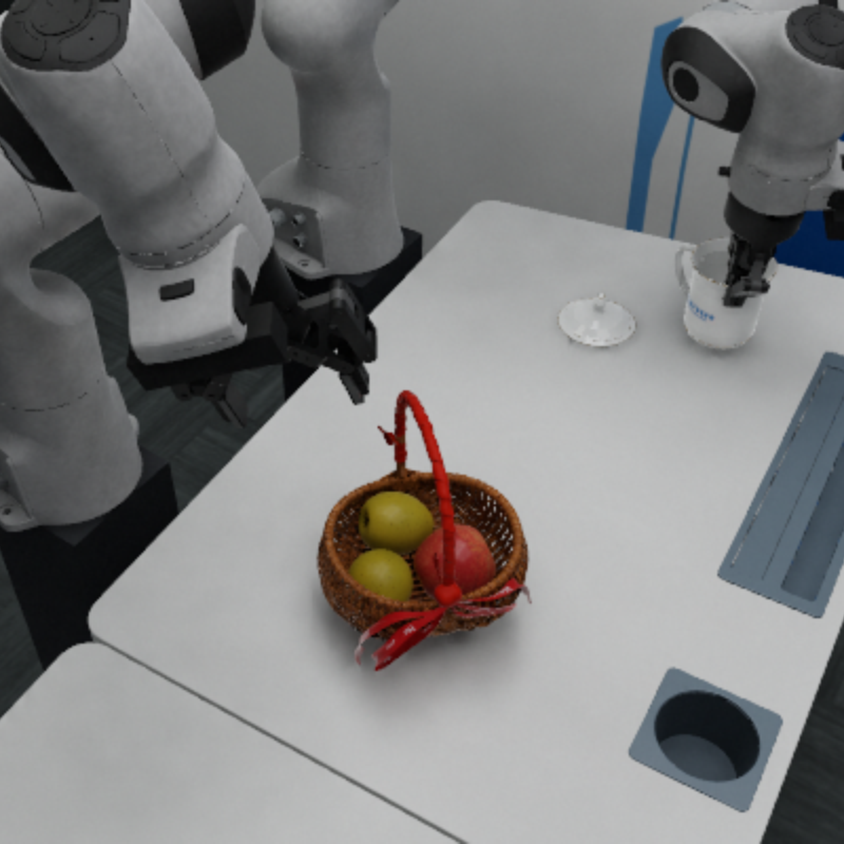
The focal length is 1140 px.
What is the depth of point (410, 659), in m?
1.010
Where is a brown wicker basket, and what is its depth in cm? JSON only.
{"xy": [452, 606], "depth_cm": 93.5}
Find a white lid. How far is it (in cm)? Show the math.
Position in the image: (604, 313)
Opposite edges: (557, 319), (635, 319)
Apparent size = 635 − 557 = 78 px
Actual size ≈ 9.1 cm
Depth = focal length × actual size / apparent size = 1140 × 9.1 / 78 = 133.0 cm
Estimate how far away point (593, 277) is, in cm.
140.9
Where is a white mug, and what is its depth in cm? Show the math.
Position in the image: (707, 321)
Opposite edges: (711, 239), (730, 347)
Apparent size = √((730 − 711)² + (347 − 239)²) = 110 px
Actual size ≈ 12.4 cm
Depth = focal length × actual size / apparent size = 1140 × 12.4 / 110 = 128.5 cm
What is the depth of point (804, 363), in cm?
128.4
